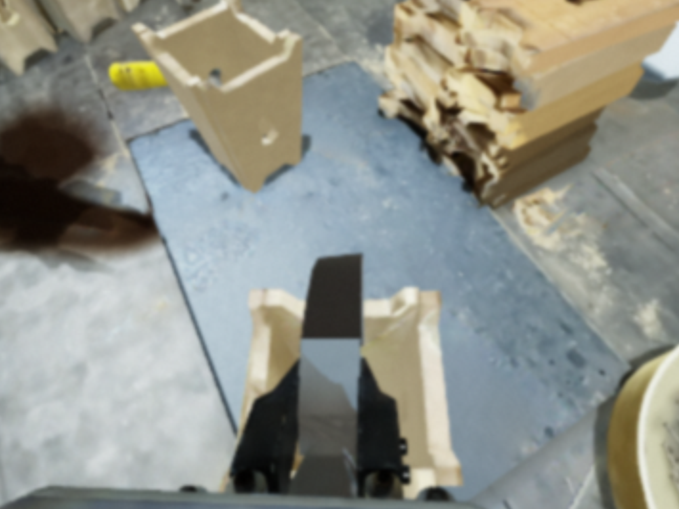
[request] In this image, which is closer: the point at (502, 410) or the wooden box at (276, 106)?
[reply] point at (502, 410)
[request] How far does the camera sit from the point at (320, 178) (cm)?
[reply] 50.0
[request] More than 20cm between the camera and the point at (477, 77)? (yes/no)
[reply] Yes.
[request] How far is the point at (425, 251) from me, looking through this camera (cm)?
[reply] 44.1
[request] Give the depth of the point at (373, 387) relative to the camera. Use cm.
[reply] 13.8
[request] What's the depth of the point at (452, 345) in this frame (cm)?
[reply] 38.6
